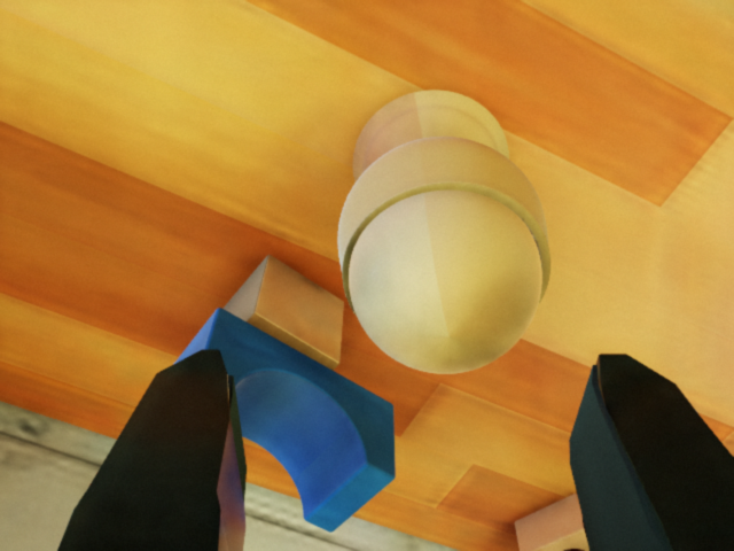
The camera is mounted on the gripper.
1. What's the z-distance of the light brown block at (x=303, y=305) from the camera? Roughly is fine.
In camera coordinates, the light brown block at (x=303, y=305) has a depth of 0.21 meters.
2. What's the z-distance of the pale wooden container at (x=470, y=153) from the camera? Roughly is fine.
In camera coordinates, the pale wooden container at (x=470, y=153) has a depth of 0.15 meters.
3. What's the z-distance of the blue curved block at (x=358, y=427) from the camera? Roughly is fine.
In camera coordinates, the blue curved block at (x=358, y=427) has a depth of 0.19 meters.
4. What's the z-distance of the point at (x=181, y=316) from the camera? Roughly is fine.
In camera coordinates, the point at (x=181, y=316) has a depth of 0.23 meters.
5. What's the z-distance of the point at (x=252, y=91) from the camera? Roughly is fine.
In camera coordinates, the point at (x=252, y=91) has a depth of 0.19 meters.
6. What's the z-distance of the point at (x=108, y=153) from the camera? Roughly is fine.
In camera coordinates, the point at (x=108, y=153) has a depth of 0.20 meters.
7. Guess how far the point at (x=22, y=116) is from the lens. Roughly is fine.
Measured from the camera, the point at (x=22, y=116) is 0.19 meters away.
